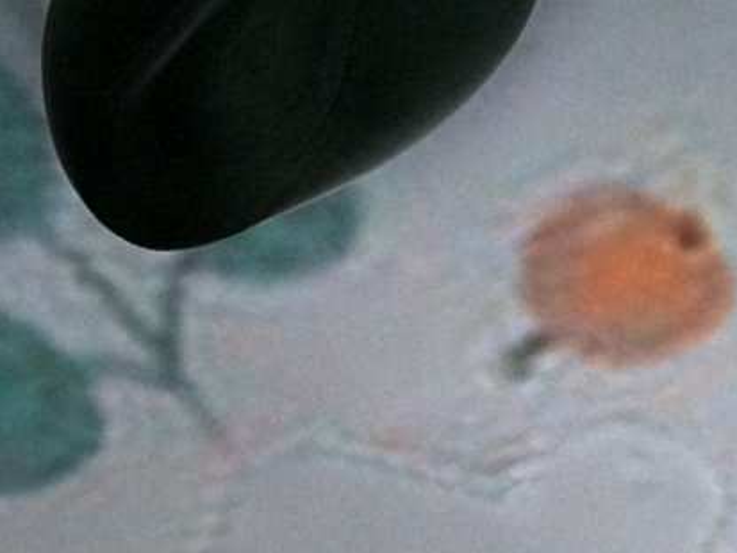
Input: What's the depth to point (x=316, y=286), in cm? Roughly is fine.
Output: 22 cm
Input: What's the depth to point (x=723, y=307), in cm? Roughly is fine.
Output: 21 cm
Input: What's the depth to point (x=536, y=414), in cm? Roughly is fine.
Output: 22 cm
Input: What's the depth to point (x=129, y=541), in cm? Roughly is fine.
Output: 24 cm
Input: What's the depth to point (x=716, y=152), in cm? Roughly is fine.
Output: 20 cm
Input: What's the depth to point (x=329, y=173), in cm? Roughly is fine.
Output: 17 cm
